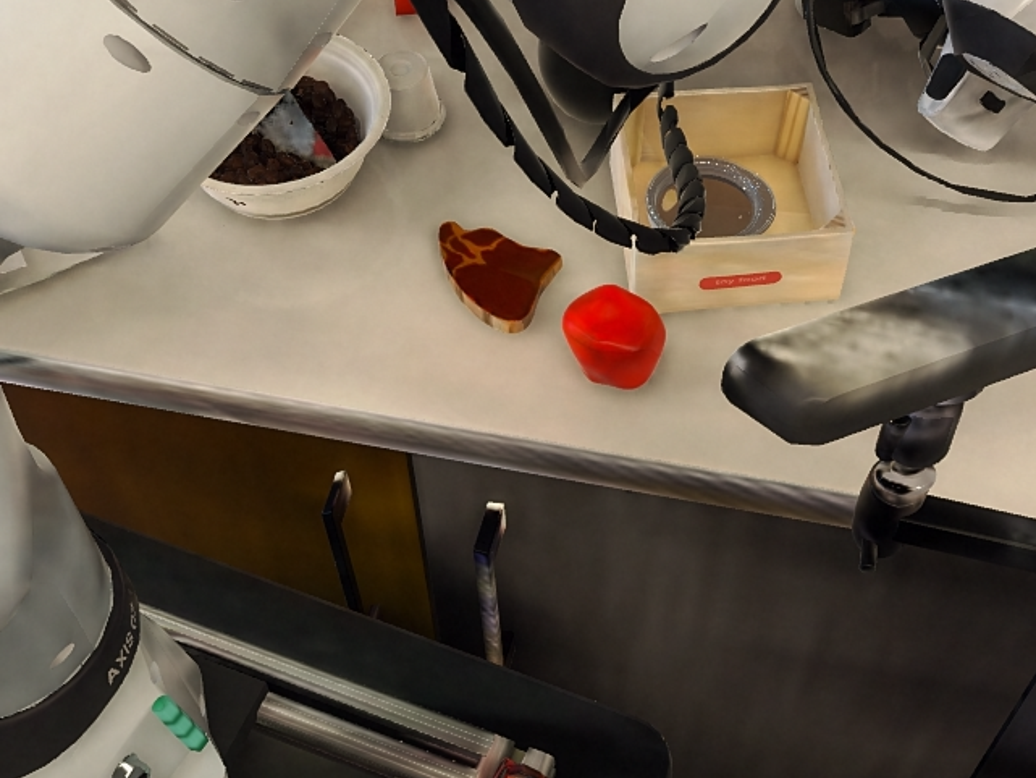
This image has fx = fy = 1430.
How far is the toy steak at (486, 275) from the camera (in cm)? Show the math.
Actual span ~ 6.8 cm
Endpoints: (441, 260), (541, 295)
Span in pixels = sqrt((541 - 441)**2 + (295 - 260)**2) = 106 px
Distance = focal length * actual span / span in pixels = 1430 * 6.8 / 106 = 91.7 cm
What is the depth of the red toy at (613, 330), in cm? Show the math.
Actual span ~ 6.4 cm
Endpoints: (593, 289), (641, 385)
Span in pixels = sqrt((641 - 593)**2 + (385 - 289)**2) = 107 px
Distance = focal length * actual span / span in pixels = 1430 * 6.4 / 107 = 85.5 cm
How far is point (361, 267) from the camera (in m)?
0.91
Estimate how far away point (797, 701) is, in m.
1.08
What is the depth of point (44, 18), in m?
0.41
